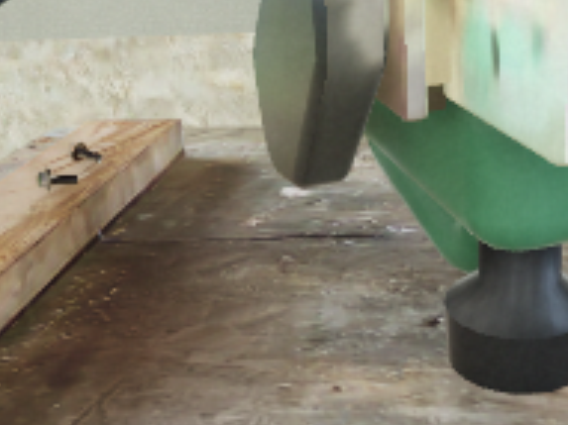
The distance between the lens and pixel x=310, y=153 is 29.7 cm.
The distance between the lens and pixel x=405, y=31 is 24.5 cm.
The distance between the lens and pixel x=477, y=182 is 25.8 cm.
The distance between the lens and pixel x=99, y=182 is 45.9 cm.
